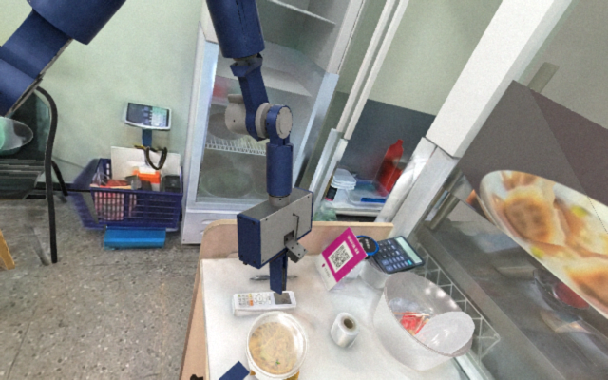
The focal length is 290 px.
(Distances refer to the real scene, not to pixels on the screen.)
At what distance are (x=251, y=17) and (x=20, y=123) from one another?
172.5 centimetres

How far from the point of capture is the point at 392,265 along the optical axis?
846 mm

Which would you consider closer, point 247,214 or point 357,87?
point 247,214

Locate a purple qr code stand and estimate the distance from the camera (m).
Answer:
(350, 254), 0.822 m

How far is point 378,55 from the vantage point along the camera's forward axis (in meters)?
1.139

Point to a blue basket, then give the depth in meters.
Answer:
(161, 214), 1.697 meters

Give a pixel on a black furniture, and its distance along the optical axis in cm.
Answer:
[18, 175], 131.0 cm

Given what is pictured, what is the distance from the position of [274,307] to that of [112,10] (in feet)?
2.087

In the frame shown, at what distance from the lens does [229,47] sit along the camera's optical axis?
365mm

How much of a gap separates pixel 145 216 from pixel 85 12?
5.099 ft

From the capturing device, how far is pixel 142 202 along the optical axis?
161.3 cm

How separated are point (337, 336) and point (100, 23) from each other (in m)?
0.721

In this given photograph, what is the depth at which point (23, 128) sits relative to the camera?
1.439m

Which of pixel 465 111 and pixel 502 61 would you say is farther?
pixel 465 111

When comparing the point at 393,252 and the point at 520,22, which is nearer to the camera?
the point at 520,22

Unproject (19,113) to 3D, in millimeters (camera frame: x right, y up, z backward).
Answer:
(-1431, 385, -1471)

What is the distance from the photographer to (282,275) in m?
0.539

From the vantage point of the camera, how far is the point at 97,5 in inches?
12.60

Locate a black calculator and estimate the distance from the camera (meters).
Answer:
[394,248], 0.900 meters

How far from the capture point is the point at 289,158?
17.77 inches

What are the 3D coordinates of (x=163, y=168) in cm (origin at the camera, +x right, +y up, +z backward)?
(-86.2, 13.2, -179.9)
